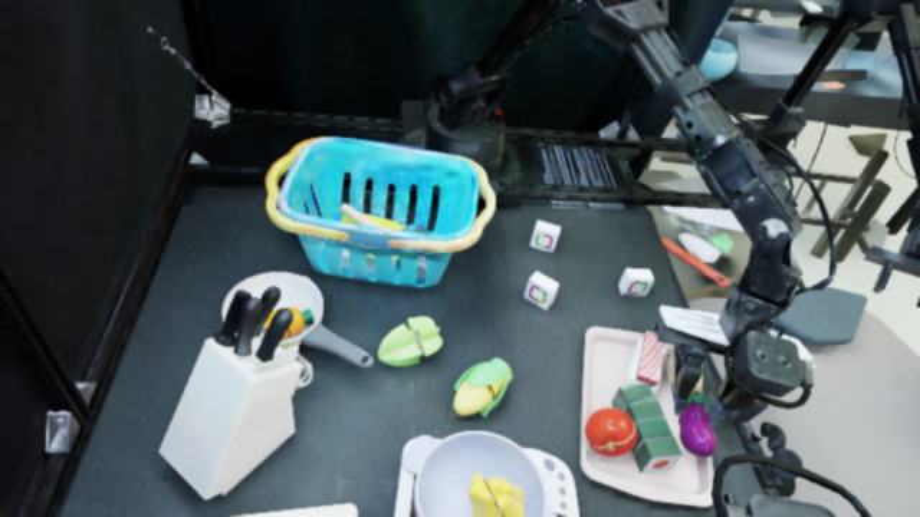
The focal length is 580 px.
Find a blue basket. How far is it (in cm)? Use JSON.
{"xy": [331, 162], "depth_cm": 82.0}
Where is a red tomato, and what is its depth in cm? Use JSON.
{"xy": [598, 435], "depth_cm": 62.6}
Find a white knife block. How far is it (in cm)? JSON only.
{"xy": [213, 434], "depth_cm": 53.8}
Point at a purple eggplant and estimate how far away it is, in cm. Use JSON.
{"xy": [690, 438], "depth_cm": 61.8}
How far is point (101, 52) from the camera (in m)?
0.65
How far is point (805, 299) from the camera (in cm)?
114.0
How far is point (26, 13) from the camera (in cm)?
50.8
